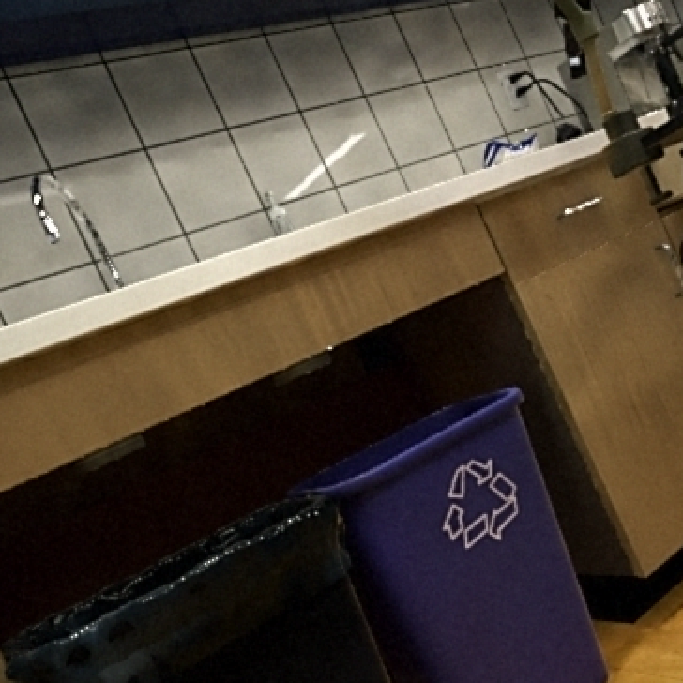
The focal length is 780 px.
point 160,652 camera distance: 0.9m.
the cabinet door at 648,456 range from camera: 1.4m.
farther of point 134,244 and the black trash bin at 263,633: Point 134,244.
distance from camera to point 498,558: 1.1m.
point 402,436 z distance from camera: 1.4m.
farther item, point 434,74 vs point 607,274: Point 434,74.
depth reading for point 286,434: 1.5m.
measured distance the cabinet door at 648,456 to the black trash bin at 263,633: 0.8m.
